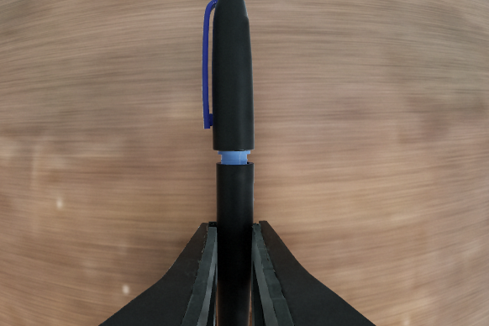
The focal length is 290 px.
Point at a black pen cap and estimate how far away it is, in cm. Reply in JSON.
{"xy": [234, 129], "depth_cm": 8.7}
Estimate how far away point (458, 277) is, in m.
0.099
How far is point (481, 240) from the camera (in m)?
0.104
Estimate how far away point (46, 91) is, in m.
0.152
